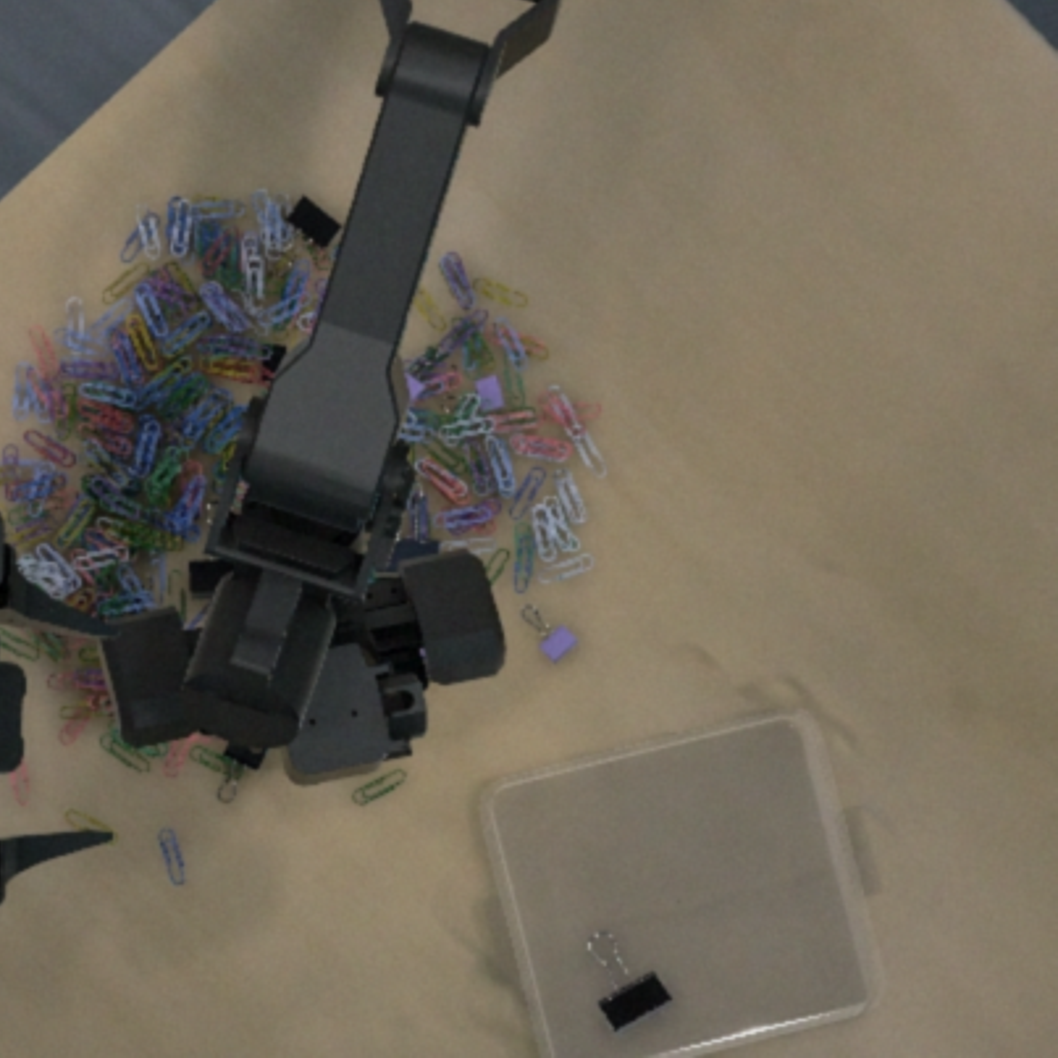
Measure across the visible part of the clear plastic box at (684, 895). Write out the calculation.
Physical size ≈ 18.9 cm
Opposite edges: (493, 943), (871, 849)
Size in pixels = √((871 - 493)² + (943 - 849)²) = 390 px
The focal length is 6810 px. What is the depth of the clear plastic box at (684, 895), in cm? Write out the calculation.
Depth = focal length · physical size / size in pixels = 6810 · 18.9 / 390 = 330.0 cm
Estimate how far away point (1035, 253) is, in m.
3.378
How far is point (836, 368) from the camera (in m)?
3.371
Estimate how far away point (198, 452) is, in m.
3.371
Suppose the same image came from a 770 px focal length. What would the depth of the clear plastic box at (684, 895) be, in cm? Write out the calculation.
Depth = focal length · physical size / size in pixels = 770 · 18.9 / 390 = 37.3 cm
